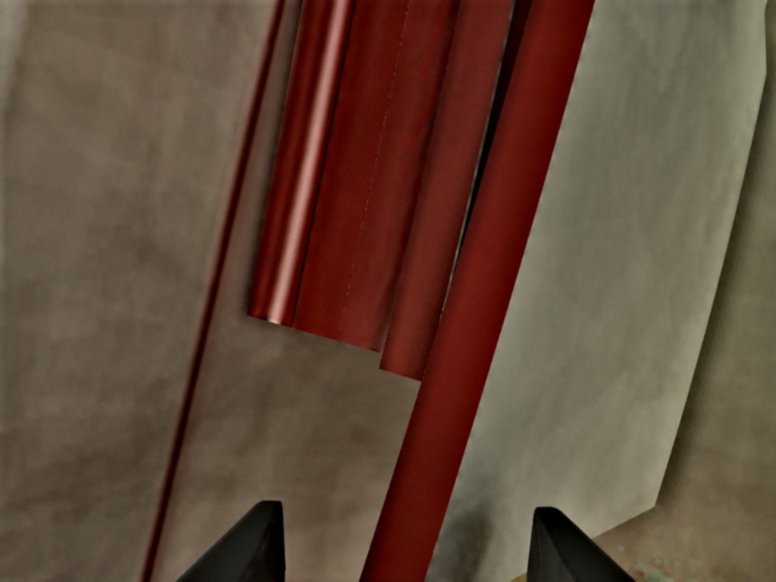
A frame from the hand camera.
Sideways adjustment for the point at (522, 524)? Estimate: 0.7 inches to the right.
How far left/right, up/down and in/out from the fingertips is the point at (519, 39)? 0.6 inches to the right, 2.4 inches up and 1.4 inches forward from the fingertips.
Give the along-axis distance from the fingertip plane to the point at (522, 524). Around 0.7 inches forward.
Should the end effector go left or right so it's aligned with the point at (636, 342)? Pretty sure it's right.
